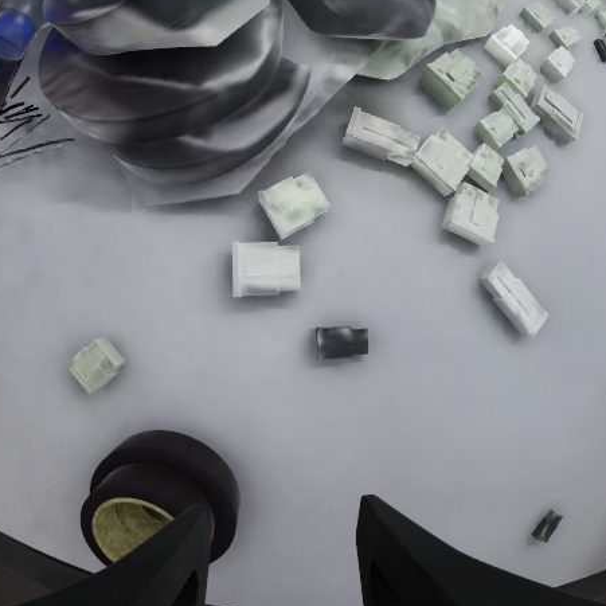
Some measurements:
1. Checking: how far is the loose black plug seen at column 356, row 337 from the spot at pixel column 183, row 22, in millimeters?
122 millimeters
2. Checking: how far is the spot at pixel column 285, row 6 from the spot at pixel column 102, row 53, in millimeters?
69 millimeters
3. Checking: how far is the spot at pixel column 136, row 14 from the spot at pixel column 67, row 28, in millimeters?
25 millimeters
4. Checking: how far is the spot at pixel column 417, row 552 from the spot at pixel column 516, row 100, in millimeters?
181 millimeters
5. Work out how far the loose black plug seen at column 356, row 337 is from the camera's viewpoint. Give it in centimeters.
13.8 centimeters
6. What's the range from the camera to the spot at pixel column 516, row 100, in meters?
0.138 meters
